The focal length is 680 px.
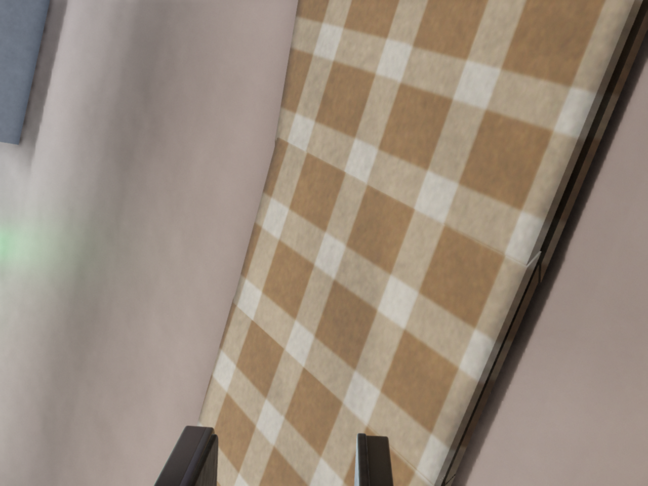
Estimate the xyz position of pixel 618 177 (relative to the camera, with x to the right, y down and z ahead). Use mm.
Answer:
(86, -19, 196)

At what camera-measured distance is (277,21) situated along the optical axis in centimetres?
32.1

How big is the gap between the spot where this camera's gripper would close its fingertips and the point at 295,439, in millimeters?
123

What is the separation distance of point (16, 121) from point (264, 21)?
0.332m

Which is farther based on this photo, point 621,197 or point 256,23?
point 256,23

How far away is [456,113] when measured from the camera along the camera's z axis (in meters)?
0.228

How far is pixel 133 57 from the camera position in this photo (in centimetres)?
43.0

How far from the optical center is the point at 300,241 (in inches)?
11.17

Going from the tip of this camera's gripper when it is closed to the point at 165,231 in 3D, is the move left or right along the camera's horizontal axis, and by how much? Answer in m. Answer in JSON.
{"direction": "left", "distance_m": 0.081}

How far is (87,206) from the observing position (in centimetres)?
46.7

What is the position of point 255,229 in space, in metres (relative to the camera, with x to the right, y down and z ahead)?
(-0.031, -0.006, 0.308)

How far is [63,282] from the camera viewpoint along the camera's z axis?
491mm

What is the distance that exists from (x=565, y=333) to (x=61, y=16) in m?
0.470

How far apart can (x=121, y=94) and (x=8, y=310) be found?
9.62 inches

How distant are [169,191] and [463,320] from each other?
219 millimetres

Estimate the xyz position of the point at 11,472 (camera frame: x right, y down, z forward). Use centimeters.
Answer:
(-25.1, 18.4, 54.2)

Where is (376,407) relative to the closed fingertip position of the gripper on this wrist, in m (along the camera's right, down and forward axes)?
(0.028, 0.006, 0.088)

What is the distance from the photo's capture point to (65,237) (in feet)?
1.615

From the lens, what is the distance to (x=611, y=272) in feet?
0.643

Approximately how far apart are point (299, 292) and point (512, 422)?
103 millimetres

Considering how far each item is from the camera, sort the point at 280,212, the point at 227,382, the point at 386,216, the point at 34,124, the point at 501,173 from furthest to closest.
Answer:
the point at 34,124, the point at 227,382, the point at 280,212, the point at 386,216, the point at 501,173

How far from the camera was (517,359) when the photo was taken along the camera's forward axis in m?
0.216

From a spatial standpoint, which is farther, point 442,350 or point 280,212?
point 280,212

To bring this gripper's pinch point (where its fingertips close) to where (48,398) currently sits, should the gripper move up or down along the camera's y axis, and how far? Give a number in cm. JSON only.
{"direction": "down", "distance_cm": 6.0}

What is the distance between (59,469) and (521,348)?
1.248 ft

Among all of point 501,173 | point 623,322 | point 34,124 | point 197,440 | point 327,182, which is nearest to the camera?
point 197,440

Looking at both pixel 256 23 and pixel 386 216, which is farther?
pixel 256 23
